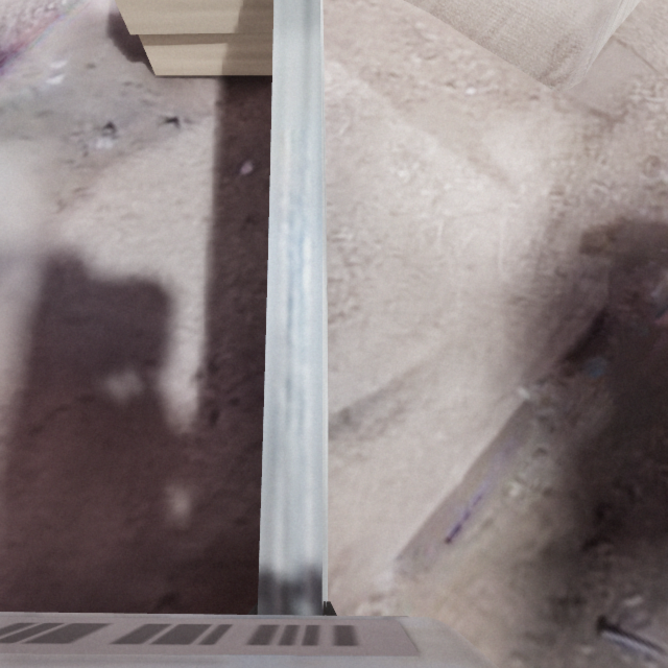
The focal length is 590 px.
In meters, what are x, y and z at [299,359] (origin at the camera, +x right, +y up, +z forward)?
(-0.010, -0.007, 0.162)

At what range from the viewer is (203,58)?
0.320 metres

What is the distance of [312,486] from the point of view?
152 millimetres

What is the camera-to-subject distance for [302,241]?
0.173 m

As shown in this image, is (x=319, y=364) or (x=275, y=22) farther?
(x=275, y=22)

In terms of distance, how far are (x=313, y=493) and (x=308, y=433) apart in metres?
0.015

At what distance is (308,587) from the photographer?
0.145 meters

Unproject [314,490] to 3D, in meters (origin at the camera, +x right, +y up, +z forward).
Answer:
(-0.005, -0.040, 0.152)

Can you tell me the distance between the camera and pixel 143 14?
27.7 centimetres

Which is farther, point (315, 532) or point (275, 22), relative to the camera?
point (275, 22)

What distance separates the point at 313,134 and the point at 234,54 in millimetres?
167

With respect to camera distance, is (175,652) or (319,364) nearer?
(175,652)

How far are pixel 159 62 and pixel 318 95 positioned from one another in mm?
178

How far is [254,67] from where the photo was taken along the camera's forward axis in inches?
12.86

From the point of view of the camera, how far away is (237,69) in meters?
0.328

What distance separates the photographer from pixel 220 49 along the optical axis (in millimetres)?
313

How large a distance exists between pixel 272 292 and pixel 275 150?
0.154ft
